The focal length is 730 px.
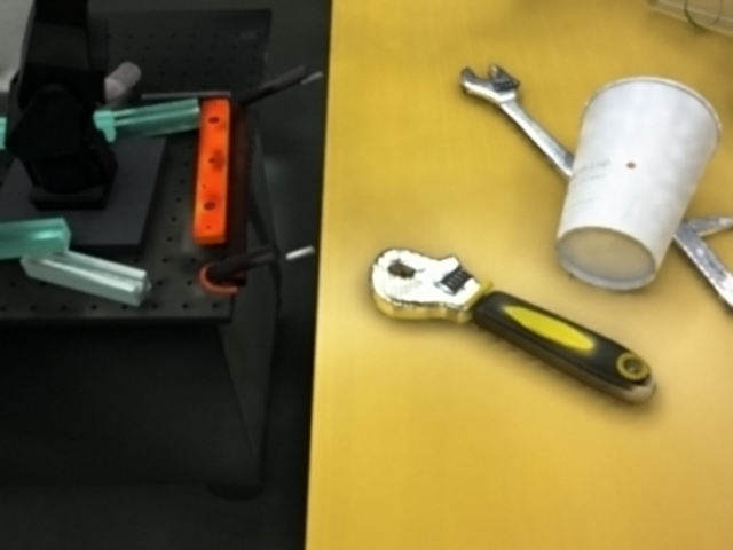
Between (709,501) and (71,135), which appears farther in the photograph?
(71,135)

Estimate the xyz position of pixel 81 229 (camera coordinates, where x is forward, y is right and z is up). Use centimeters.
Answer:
(63.4, -24.8, 3.9)

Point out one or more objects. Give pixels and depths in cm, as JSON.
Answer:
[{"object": "silver wrench", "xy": [509, 86], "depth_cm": 55.1}, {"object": "white paper cup", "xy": [643, 164], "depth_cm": 41.1}, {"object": "yellow black handled wrench", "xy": [518, 325], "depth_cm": 40.1}]

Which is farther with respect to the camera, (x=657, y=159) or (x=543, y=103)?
(x=543, y=103)

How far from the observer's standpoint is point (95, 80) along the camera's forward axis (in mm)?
557

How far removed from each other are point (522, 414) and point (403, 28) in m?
0.376

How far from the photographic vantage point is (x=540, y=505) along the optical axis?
1.167 feet

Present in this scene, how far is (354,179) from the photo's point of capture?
50.5 centimetres

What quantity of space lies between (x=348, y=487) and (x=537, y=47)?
1.347 ft

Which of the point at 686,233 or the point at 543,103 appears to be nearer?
the point at 686,233

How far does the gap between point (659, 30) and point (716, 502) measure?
42.1cm

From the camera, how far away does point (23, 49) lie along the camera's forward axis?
562 millimetres

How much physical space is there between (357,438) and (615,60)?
0.395 m

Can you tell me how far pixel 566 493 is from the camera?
36.0 cm

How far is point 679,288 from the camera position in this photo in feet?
1.447

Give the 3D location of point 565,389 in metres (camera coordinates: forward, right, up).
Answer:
(0.397, 0.109, -0.062)

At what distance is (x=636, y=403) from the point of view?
38.3 cm

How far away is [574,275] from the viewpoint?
44.3cm
